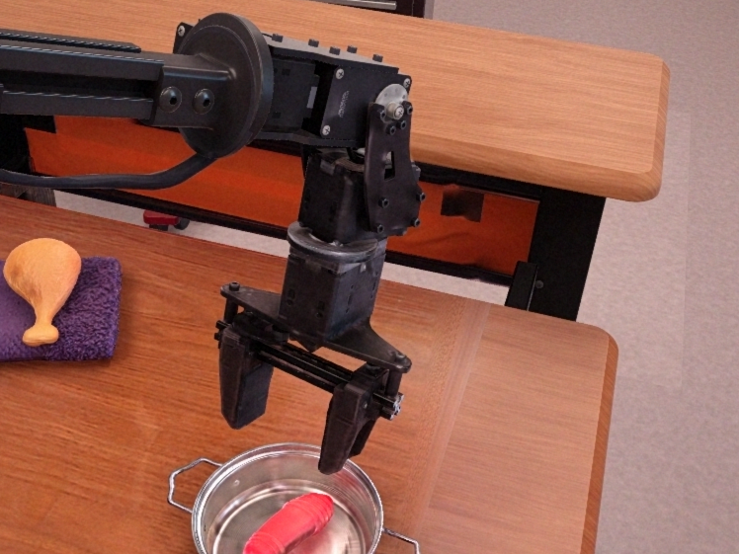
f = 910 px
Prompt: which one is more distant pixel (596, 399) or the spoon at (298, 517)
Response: pixel (596, 399)

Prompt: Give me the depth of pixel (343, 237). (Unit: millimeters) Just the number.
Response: 390

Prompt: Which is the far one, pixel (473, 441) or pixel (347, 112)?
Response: pixel (473, 441)

